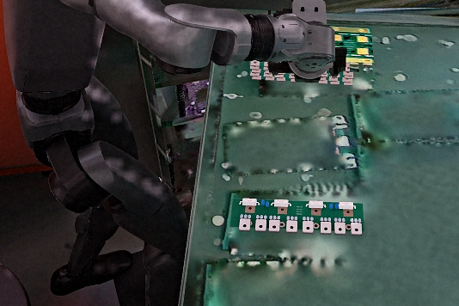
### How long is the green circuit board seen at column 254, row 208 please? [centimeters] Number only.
18.4

